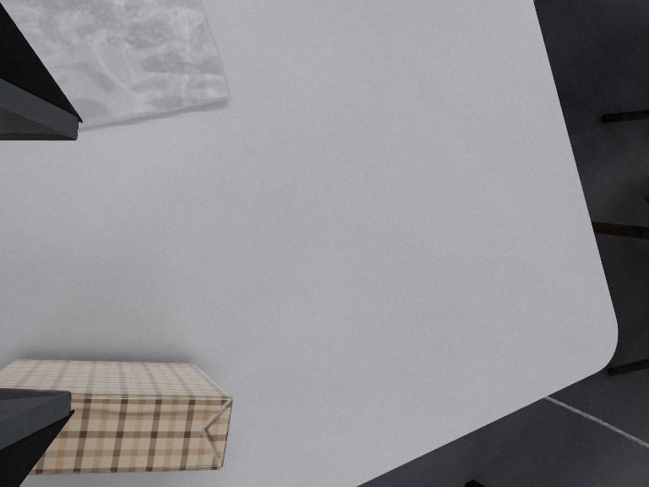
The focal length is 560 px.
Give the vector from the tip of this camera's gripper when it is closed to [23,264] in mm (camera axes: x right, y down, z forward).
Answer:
(-88, 6, 154)

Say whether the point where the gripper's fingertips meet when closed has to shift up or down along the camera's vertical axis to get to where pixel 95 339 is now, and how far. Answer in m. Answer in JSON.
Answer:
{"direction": "down", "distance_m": 0.050}

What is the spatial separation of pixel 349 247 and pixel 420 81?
0.138m

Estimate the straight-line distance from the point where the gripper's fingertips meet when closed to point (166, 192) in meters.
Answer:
0.189

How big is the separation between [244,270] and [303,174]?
7.6 cm

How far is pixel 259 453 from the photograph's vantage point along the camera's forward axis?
0.350 m

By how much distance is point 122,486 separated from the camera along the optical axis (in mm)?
320

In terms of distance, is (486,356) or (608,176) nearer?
(486,356)

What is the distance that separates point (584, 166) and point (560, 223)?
116.9cm

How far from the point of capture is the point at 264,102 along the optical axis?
14.49 inches

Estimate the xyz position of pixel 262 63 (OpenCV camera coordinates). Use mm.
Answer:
(-41, -119, 369)

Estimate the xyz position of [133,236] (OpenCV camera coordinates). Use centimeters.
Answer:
(-11.4, -0.4, 33.2)

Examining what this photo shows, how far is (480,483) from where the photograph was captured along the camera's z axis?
4.299 ft

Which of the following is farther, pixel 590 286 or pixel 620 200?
pixel 620 200

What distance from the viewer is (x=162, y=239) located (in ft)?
1.109

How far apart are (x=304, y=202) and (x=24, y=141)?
0.558ft

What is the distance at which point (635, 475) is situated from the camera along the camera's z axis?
4.845ft

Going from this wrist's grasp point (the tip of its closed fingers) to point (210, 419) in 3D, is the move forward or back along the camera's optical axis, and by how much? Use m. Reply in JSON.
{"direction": "forward", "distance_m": 0.084}

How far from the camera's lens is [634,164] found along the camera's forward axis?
155.3 cm

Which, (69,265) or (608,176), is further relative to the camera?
(608,176)

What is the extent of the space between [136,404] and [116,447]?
0.060ft

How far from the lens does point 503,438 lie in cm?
134.1

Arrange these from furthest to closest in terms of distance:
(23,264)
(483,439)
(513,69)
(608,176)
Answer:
1. (608,176)
2. (483,439)
3. (513,69)
4. (23,264)

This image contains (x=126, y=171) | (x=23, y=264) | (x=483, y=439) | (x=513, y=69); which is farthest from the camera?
(x=483, y=439)

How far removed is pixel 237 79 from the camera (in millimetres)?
362

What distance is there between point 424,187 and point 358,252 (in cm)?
7.3

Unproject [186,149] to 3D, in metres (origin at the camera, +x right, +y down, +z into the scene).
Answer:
(-0.086, -0.059, 0.347)
